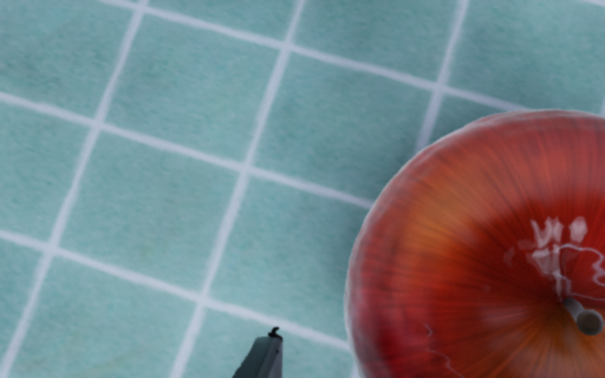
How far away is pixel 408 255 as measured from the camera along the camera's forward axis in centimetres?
10.8

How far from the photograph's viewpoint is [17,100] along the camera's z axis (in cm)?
18.8

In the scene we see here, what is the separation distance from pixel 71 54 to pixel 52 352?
0.088 meters

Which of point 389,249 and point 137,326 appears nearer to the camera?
point 389,249

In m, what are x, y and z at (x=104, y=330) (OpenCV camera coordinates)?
(-0.055, 0.040, 0.174)

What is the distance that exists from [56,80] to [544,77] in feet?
0.475

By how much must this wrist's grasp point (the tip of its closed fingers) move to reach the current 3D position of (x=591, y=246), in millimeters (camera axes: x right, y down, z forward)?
(-1, -29, -13)

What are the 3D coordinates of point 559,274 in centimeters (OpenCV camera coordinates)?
(4.3, 1.4, 10.4)

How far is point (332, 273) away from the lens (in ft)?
0.566

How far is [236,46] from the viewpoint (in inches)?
7.37

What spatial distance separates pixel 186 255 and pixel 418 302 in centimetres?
8.9

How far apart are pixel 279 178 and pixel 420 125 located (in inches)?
1.70

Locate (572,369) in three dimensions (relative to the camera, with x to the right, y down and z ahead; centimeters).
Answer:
(4.3, 2.9, 9.9)

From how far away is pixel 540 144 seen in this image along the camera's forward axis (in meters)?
0.108

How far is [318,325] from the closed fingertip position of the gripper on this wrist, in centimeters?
7.1

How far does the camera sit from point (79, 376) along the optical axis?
0.172m

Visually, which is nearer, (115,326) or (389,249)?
(389,249)

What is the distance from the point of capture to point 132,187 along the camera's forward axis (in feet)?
0.596

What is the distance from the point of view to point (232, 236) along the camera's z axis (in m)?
0.177

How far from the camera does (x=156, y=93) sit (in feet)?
0.612

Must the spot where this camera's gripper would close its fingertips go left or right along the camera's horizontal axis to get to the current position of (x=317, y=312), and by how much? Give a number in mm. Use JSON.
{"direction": "left", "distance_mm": 44}

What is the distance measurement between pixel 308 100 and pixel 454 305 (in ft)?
0.311

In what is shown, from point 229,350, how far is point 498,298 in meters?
0.090
